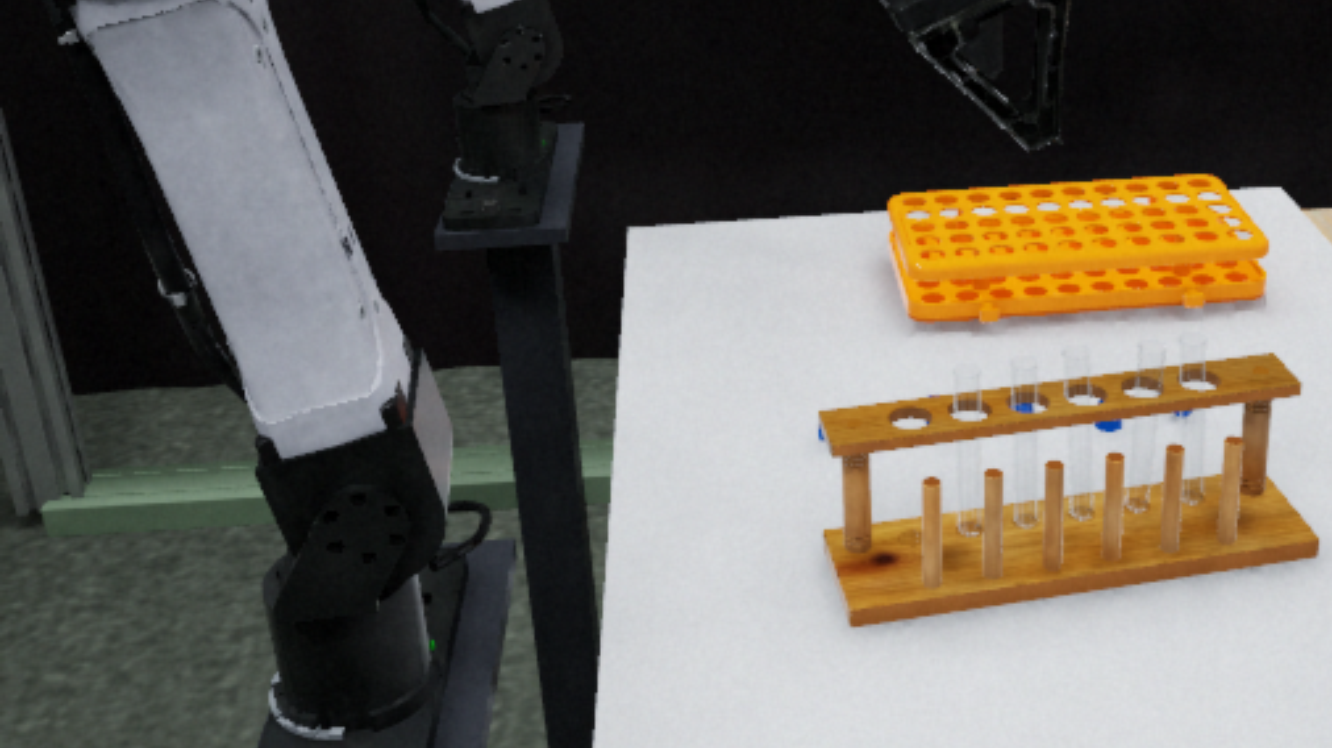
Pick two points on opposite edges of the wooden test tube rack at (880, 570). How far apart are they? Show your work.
Actual size: about 22.3 cm
Edge pixels: (842, 518), (1268, 462)
Size in pixels = sqrt((1268 - 842)^2 + (518 - 462)^2) = 430 px
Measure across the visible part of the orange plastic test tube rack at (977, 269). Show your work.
Actual size: about 25.1 cm
Edge pixels: (890, 260), (1266, 236)
Size in pixels = sqrt((1266 - 890)^2 + (260 - 236)^2) = 377 px
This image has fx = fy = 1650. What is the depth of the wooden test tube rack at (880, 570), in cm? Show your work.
Depth = focal length * actual size / size in pixels = 1650 * 22.3 / 430 = 85.6 cm
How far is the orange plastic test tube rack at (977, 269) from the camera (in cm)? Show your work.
Depth = focal length * actual size / size in pixels = 1650 * 25.1 / 377 = 109.9 cm
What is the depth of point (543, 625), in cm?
143.3
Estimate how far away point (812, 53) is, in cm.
215.6
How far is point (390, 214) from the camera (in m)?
2.178
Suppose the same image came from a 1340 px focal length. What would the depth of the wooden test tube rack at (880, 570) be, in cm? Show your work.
Depth = focal length * actual size / size in pixels = 1340 * 22.3 / 430 = 69.5 cm
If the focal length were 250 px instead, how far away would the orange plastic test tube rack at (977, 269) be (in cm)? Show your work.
Depth = focal length * actual size / size in pixels = 250 * 25.1 / 377 = 16.6 cm
